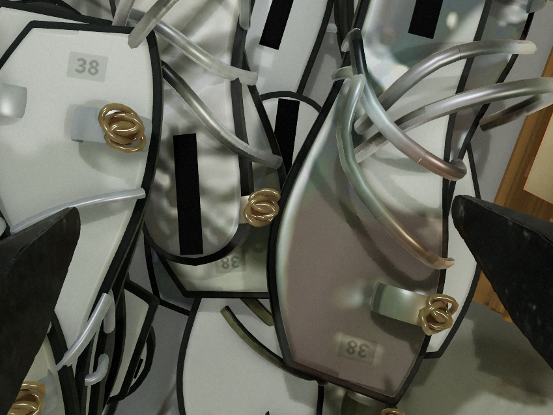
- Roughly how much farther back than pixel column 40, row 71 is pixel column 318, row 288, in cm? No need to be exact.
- 4 centimeters
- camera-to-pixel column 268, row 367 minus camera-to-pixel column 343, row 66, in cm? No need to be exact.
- 5 centimeters
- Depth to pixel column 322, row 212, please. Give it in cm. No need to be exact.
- 27 centimeters
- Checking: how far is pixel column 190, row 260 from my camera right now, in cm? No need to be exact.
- 28 centimeters
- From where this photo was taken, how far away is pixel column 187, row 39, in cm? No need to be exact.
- 26 centimeters
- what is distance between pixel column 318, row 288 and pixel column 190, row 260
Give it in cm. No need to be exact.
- 7 centimeters
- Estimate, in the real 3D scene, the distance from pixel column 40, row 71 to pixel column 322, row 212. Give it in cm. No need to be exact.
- 15 centimeters
